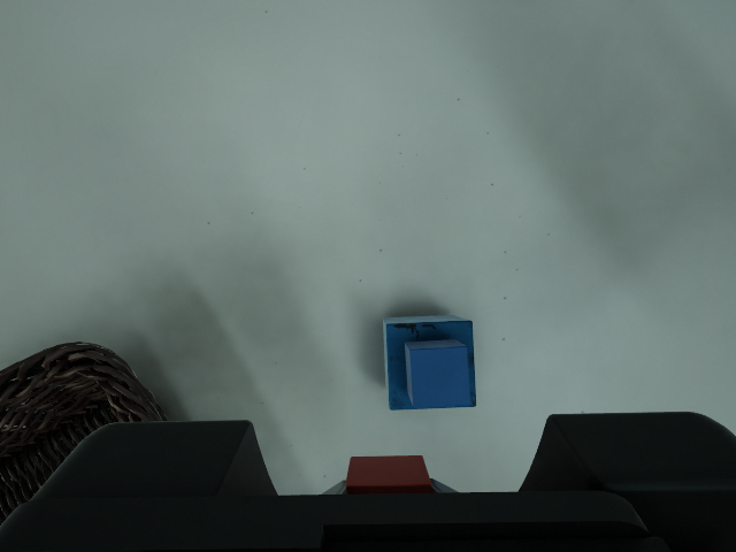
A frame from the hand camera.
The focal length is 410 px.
What's the straight distance from point [584, 384] over to the small dark blue block at pixel [442, 370]? Give it in cm. Tell me briefly.
14.1cm
how far point [52, 336] from point [633, 110]
Give it in cm. Tell me briefly.
I'd say 43.8cm.
I'd like the distance from the camera to point [266, 20]. Give it in cm. Tell me briefly.
29.2cm from the camera.
What's the spatial distance between point [50, 334] and point [377, 10]? Give it in cm. Tell me briefly.
I get 32.5cm.
How much is the distance from point [496, 459] to point [266, 20]? Give it in cm. Tell me briefly.
Looks like 34.9cm.
Looking at this photo, what's the depth of point [377, 10]? Give it in cm. Tell me briefly.
Approximately 29.3cm.
Point [496, 459] or the small dark blue block at pixel [442, 370], which one's closer? Tell me briefly.
That would be the small dark blue block at pixel [442, 370].
